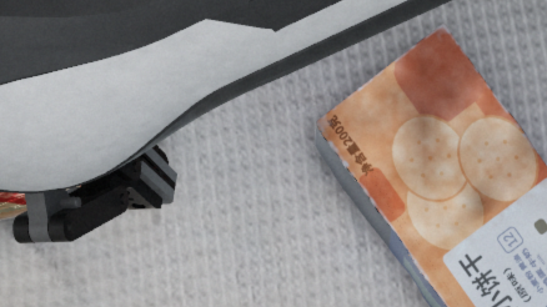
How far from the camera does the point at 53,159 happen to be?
0.63m

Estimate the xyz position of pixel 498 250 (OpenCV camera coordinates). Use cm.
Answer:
(12.7, 5.5, 115.5)

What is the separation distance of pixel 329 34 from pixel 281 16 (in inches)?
0.82

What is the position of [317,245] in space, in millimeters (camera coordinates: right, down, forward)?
(26, 54, 1204)

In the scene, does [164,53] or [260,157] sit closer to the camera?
[164,53]

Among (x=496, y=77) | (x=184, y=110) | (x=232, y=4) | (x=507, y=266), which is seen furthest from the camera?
(x=496, y=77)

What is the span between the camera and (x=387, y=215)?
3.807 ft

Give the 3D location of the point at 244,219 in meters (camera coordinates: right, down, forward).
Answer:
(-0.017, 0.039, 1.208)

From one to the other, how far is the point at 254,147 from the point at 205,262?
0.250 feet

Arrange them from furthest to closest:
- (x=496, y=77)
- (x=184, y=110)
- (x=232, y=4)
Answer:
(x=496, y=77) → (x=184, y=110) → (x=232, y=4)

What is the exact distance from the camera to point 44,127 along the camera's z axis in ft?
2.01

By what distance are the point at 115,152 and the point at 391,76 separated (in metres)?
0.56

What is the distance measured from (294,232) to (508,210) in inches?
5.12

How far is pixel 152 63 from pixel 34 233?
0.26 metres

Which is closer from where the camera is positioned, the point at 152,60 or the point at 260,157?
the point at 152,60

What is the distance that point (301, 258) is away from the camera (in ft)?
3.94

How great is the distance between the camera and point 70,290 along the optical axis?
1195 millimetres

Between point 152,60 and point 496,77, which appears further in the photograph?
point 496,77

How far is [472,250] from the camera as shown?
1.16 m

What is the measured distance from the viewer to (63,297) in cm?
119.3

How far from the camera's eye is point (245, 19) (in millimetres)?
591

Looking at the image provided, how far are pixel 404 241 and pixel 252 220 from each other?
0.10 metres

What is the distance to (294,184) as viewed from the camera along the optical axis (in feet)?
3.99
